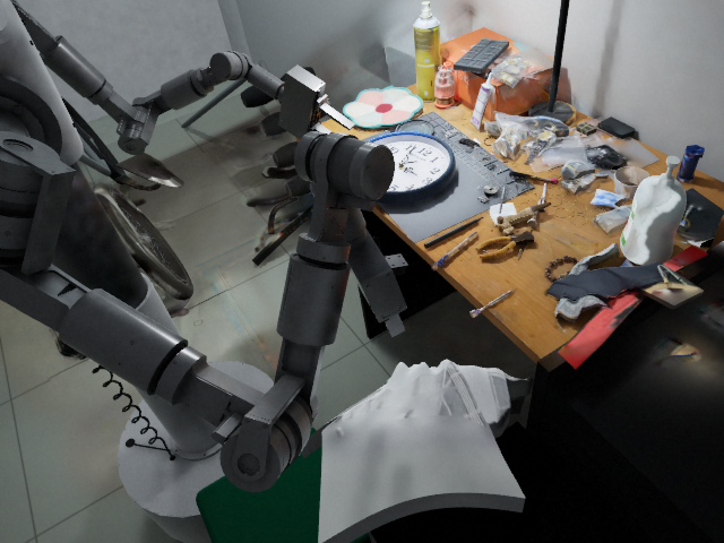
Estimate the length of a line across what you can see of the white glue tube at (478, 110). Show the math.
Physical span ≈ 11.6 cm
Edge pixels: (474, 127), (487, 83)
Span in pixels = sqrt((487 - 474)^2 + (127 - 83)^2) = 46 px
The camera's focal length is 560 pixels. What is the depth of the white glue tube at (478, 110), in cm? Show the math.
Depth = focal length * physical span / span in pixels = 560 * 11.6 / 46 = 141.2 cm
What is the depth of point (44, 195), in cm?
60.0
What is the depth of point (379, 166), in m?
0.592
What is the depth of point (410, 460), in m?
0.813
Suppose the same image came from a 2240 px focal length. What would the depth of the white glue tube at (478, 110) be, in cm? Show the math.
Depth = focal length * physical span / span in pixels = 2240 * 11.6 / 46 = 564.9 cm
